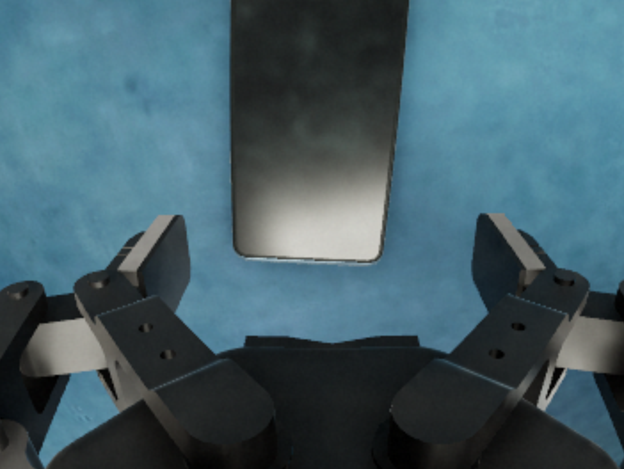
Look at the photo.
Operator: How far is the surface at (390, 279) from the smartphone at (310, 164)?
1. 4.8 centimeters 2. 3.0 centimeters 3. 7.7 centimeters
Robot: 3.
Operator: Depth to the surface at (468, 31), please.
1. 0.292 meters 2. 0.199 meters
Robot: 2.
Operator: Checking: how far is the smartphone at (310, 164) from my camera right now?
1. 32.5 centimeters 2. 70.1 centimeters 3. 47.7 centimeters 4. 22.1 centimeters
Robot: 4.
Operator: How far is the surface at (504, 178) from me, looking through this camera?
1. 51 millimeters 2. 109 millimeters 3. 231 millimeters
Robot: 3.
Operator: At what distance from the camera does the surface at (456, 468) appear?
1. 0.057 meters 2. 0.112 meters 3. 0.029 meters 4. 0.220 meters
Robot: 1.
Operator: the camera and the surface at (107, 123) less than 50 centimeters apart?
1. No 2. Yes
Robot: 2.
